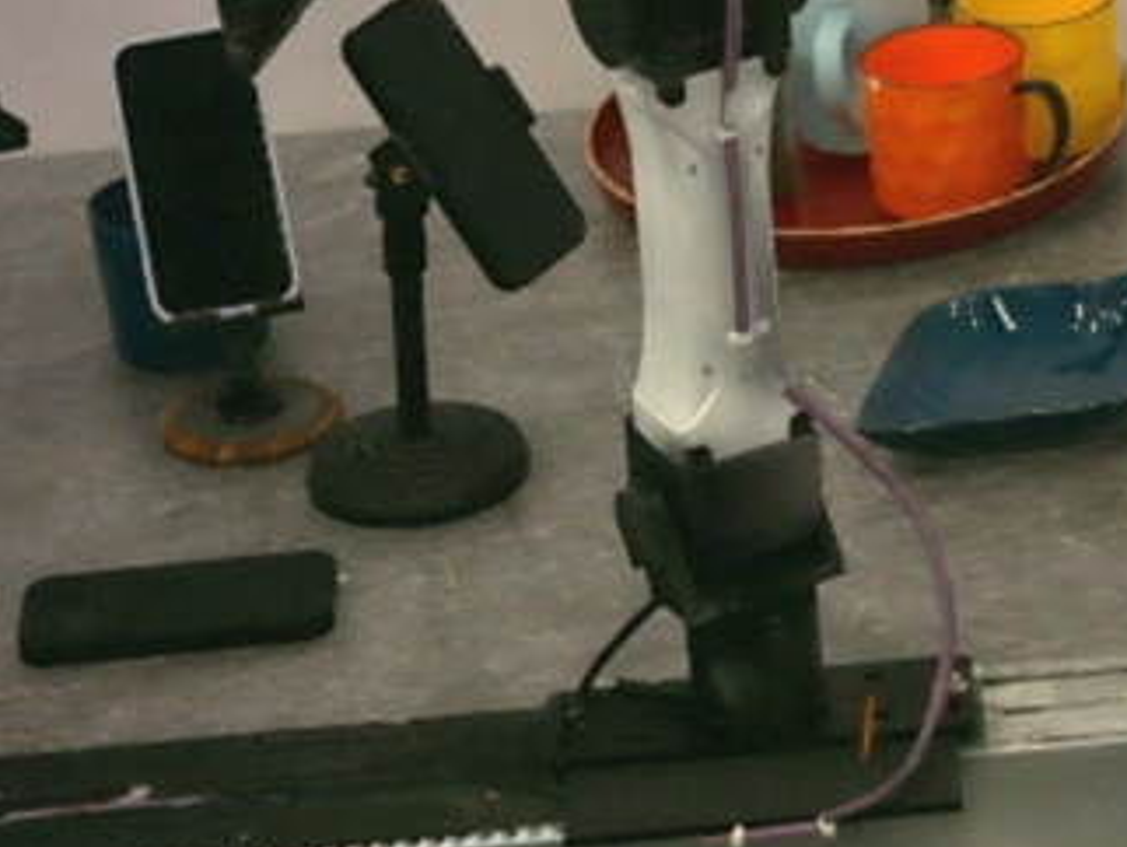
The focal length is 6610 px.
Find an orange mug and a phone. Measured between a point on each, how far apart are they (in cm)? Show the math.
Orange mug: pixel (957, 141), depth ~ 351.0 cm
Phone: pixel (176, 159), depth ~ 335.6 cm
Gap in the image plane ~ 39.0 cm
Depth gap = 351.0 - 335.6 = 15.4 cm
Distance = sqrt(gap in the image plane**2 + depth gap**2) = sqrt(39.0**2 + 15.4**2) = 41.9 cm
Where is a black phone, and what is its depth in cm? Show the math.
Position in the image: (460, 106)
Opposite edges: (378, 9), (550, 269)
Size in pixels = sqrt((550 - 378)**2 + (269 - 9)**2) = 312 px
Real size ~ 15.2 cm
Depth = focal length * real size / size in pixels = 6610 * 15.2 / 312 = 322.0 cm
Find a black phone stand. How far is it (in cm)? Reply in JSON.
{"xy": [376, 456], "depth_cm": 329.6}
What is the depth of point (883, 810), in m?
2.962
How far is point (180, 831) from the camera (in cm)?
300.1
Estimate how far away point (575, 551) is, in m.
3.235
